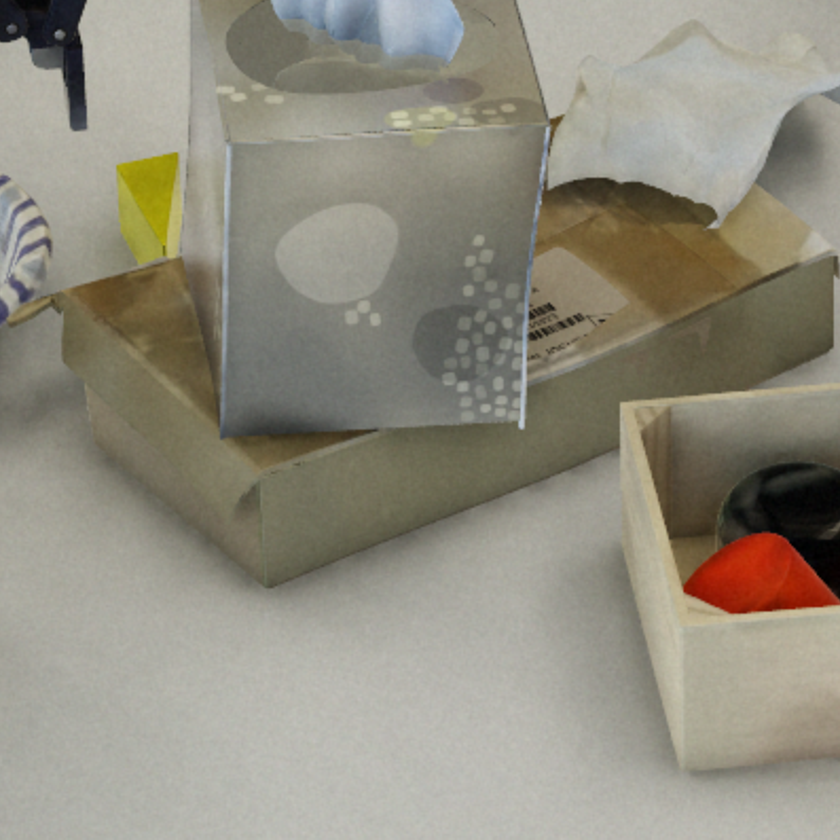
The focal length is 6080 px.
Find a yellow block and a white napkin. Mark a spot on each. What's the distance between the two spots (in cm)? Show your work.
Yellow block: at (138, 185), depth: about 229.2 cm
White napkin: at (659, 130), depth: about 225.5 cm
Offset across the image: about 19.6 cm
Depth offset = 229.2 - 225.5 = 3.7 cm
Distance = sqrt(offset across the image^2 + depth offset^2) = sqrt(19.6^2 + 3.7^2) = 19.9 cm
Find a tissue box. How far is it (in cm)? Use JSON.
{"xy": [358, 49], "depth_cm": 207.8}
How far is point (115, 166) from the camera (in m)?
2.36
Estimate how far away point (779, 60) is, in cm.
237.5
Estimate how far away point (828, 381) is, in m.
2.23
